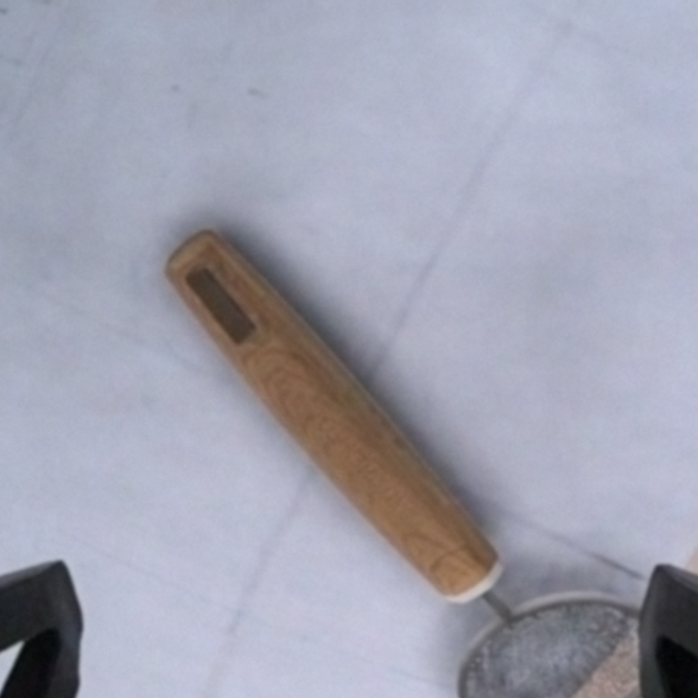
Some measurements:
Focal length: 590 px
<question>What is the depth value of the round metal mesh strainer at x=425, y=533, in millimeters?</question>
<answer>145 millimeters</answer>
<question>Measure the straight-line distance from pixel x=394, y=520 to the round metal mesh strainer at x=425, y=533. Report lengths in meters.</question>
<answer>0.01 meters</answer>
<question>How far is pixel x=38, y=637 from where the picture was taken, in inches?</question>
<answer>3 inches</answer>
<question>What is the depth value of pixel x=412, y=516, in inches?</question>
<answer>6 inches</answer>
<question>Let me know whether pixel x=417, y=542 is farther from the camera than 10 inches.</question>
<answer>Nope</answer>
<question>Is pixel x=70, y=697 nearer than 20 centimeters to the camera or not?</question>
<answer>Yep</answer>
